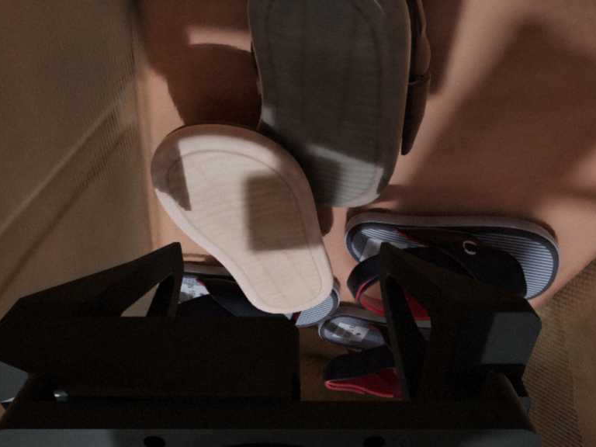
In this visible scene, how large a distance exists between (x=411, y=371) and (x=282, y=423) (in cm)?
8.3

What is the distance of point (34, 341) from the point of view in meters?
0.093

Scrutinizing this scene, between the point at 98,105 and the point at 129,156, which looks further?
the point at 129,156

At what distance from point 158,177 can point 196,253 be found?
0.418ft

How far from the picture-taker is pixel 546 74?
0.612 ft

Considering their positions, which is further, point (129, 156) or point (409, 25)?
point (129, 156)

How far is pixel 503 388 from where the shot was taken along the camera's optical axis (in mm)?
83

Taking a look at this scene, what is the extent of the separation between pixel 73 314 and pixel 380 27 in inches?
4.32

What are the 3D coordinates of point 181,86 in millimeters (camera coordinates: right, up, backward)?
(-57, 67, -208)

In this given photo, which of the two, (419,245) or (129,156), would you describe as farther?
(419,245)

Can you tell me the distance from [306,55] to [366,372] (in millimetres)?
232

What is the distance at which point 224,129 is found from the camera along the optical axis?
0.570 ft

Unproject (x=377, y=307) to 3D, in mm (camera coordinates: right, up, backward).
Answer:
(46, -48, -244)

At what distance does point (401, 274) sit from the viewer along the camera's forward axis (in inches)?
5.74

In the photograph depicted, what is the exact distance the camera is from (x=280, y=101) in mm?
165

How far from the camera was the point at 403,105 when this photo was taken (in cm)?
15.0

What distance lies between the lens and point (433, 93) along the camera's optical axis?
19.8 centimetres

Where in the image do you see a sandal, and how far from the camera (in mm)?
(202,165), 179 mm
